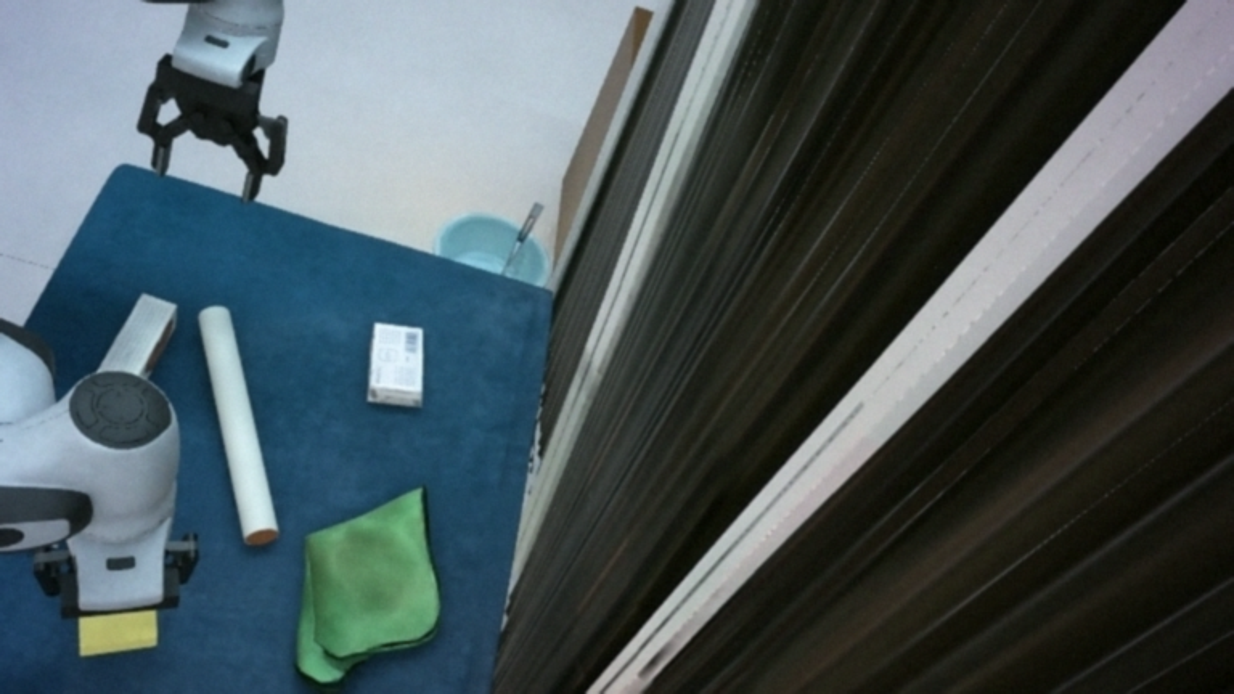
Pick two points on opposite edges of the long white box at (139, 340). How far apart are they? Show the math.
Real span ≈ 5.5 cm
Endpoints: (120, 329), (162, 353)
Apparent span = √((162 - 120)² + (353 - 329)²) = 48 px
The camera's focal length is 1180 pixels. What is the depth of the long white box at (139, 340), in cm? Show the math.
Distance = focal length · real span / apparent span = 1180 · 5.5 / 48 = 135.2 cm
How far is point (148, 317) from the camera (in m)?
1.333
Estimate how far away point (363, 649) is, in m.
1.201
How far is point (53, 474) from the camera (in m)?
0.856
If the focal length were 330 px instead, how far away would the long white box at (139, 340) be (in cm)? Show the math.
Distance = focal length · real span / apparent span = 330 · 5.5 / 48 = 37.8 cm
